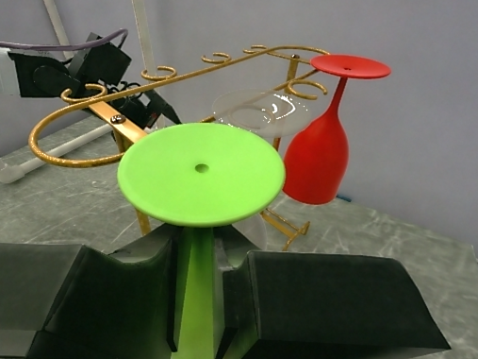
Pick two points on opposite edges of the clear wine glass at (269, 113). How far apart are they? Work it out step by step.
True size ≈ 6.4 cm
Edges: (213, 113), (311, 113)
Size in the image = 311 - 213 = 98 px
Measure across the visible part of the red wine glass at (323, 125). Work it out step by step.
True size ≈ 18.0 cm
Edges: (291, 198), (355, 55)
Size in the image = √((355 - 291)² + (198 - 55)²) = 157 px
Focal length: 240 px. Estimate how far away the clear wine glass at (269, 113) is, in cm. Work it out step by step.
Depth = focal length · true size / size in the image = 240 · 6.4 / 98 = 15.7 cm
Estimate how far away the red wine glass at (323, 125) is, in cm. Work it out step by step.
Depth = focal length · true size / size in the image = 240 · 18.0 / 157 = 27.5 cm
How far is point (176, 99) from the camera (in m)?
0.70
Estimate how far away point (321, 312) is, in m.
0.03
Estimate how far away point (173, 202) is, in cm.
9.4
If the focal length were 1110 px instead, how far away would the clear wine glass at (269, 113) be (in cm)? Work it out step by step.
Depth = focal length · true size / size in the image = 1110 · 6.4 / 98 = 72.5 cm
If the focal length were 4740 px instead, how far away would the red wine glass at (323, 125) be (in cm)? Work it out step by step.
Depth = focal length · true size / size in the image = 4740 · 18.0 / 157 = 543.4 cm
